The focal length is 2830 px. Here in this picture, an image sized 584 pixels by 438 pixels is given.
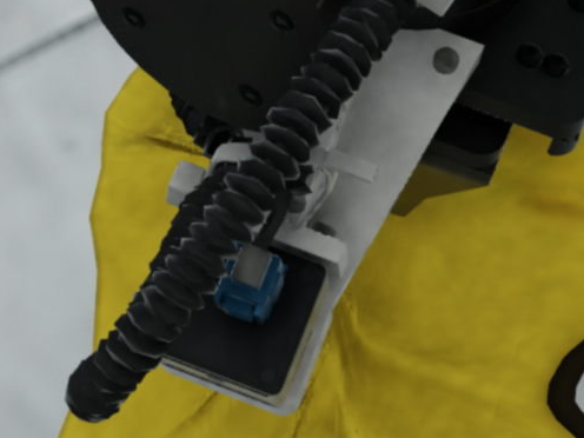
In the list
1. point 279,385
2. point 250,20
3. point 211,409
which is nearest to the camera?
point 250,20

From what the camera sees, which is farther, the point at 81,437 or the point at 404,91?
the point at 81,437

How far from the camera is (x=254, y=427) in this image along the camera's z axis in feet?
2.308

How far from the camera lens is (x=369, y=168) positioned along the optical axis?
1.809ft

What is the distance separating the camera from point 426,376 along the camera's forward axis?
0.703m

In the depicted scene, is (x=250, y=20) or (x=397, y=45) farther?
(x=397, y=45)

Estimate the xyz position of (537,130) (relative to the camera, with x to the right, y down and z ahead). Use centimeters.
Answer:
(5.3, -1.9, 61.2)

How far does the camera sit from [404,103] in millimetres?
603

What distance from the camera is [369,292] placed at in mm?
720

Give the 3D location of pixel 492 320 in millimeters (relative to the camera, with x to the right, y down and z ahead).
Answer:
(50, 25, 712)

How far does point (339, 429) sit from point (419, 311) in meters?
0.037

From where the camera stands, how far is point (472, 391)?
0.701 metres

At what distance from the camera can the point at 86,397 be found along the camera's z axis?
481mm

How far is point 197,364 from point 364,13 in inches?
4.80

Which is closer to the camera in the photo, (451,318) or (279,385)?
(279,385)

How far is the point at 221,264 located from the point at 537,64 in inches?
6.58

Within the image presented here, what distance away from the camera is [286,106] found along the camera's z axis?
472 mm

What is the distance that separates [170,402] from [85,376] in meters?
0.221

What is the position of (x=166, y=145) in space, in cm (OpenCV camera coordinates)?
(-3.2, -1.9, 72.3)

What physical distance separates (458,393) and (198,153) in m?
0.089

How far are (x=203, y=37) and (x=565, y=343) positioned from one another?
22.0 centimetres

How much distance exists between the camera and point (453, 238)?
71.4 centimetres

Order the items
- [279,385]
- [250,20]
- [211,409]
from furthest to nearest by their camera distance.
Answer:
1. [211,409]
2. [279,385]
3. [250,20]
